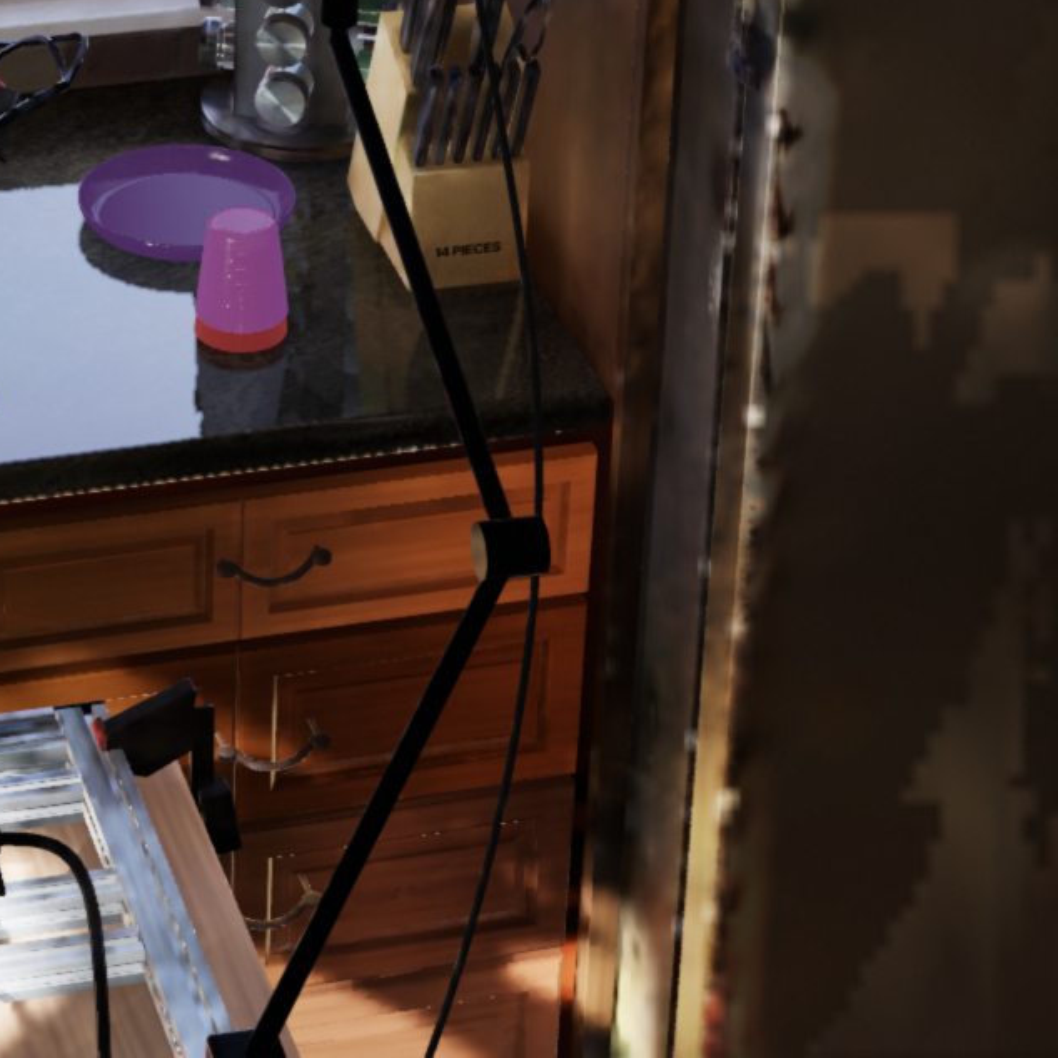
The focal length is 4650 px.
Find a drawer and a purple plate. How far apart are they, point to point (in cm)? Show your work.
Drawer: at (334, 534), depth ≈ 375.5 cm
Purple plate: at (151, 196), depth ≈ 401.6 cm
Difference in the image plane ≈ 31.3 cm
Depth difference = 401.6 - 375.5 = 26.1 cm
Straight-line distance = √(difference in the image plane² + depth difference²) = √(31.3² + 26.1²) = 40.8 cm
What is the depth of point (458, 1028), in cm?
404.5
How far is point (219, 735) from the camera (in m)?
3.815
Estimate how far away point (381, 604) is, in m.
3.799
